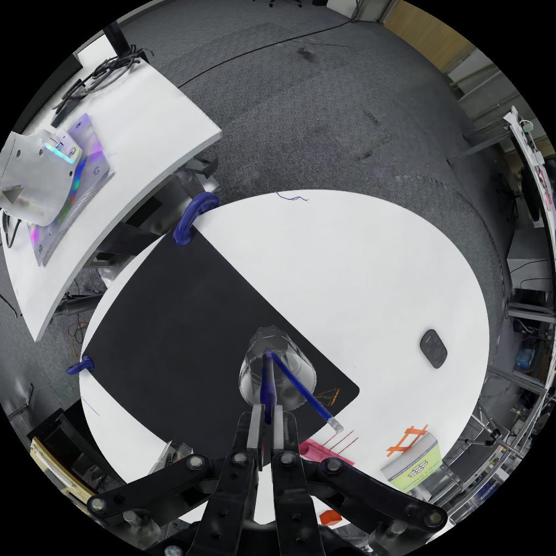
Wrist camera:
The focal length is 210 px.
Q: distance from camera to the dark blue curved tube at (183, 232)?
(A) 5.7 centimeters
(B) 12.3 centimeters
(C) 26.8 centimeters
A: C
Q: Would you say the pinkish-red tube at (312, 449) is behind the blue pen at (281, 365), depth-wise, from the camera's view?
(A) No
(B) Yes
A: B
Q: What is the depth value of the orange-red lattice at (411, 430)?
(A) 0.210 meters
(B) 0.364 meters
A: B
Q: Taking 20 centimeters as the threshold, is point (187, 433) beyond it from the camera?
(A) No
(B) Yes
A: B
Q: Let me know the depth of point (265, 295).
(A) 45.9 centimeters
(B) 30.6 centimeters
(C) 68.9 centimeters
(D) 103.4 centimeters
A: B
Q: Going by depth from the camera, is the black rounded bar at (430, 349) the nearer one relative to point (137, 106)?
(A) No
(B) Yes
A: A
